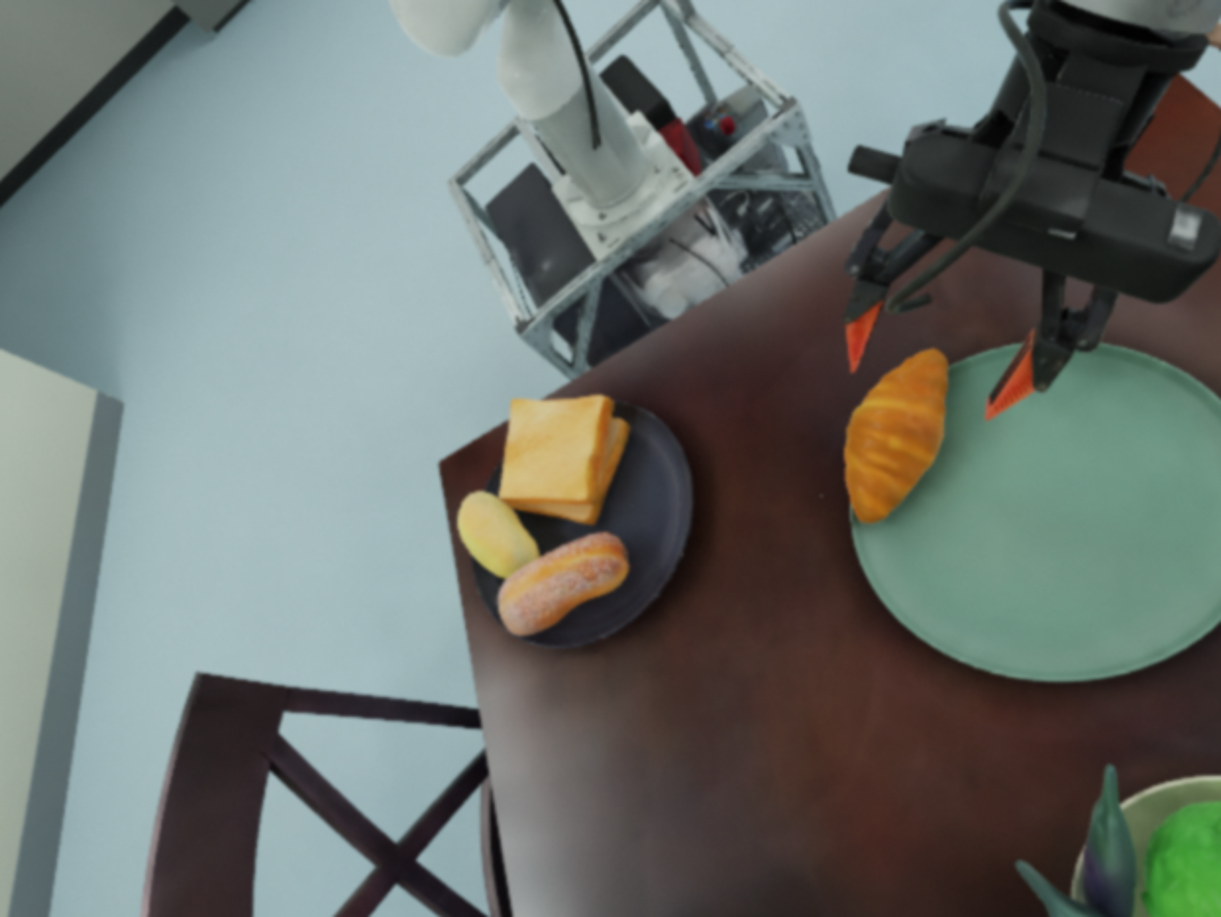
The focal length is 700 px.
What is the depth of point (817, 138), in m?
1.723
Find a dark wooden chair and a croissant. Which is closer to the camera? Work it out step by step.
Dark wooden chair: at (199, 859), depth ≈ 66.7 cm
Croissant: at (907, 446), depth ≈ 53.3 cm
Comparison: 53.3 < 66.7
Answer: croissant
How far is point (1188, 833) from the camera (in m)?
0.361
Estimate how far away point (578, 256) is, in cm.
120.0
